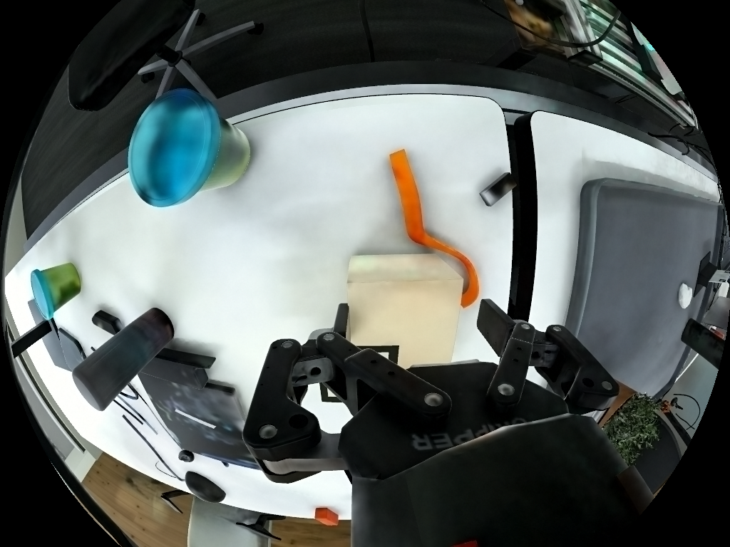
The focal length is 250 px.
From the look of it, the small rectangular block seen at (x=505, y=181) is 7in from the camera.
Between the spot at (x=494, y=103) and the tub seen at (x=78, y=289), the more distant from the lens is the tub seen at (x=78, y=289).
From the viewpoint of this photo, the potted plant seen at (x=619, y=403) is 7in away.
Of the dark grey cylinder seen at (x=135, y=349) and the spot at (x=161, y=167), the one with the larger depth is the dark grey cylinder seen at (x=135, y=349).
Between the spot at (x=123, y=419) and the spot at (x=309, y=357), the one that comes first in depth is the spot at (x=309, y=357).
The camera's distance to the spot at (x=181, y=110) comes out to 4in.
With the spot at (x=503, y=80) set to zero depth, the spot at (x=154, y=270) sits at -3in.
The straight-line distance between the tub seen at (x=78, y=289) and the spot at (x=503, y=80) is 28in.
